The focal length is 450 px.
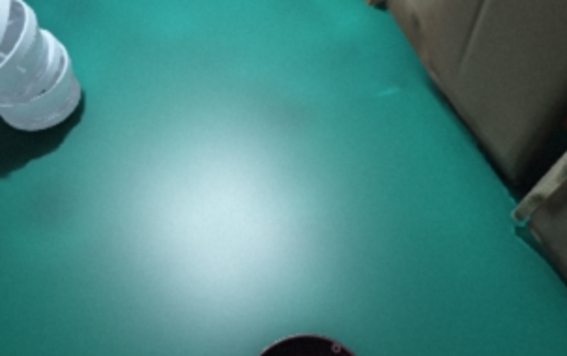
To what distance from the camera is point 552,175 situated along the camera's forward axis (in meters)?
0.209

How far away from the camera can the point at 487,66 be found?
25.2 cm

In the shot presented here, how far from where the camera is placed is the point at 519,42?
0.223 m

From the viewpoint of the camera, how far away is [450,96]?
0.980 ft

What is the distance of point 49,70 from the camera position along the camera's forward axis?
0.279m

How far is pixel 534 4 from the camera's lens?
208 mm

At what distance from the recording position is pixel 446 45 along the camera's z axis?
287mm

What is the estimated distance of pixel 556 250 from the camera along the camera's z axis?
0.231 m
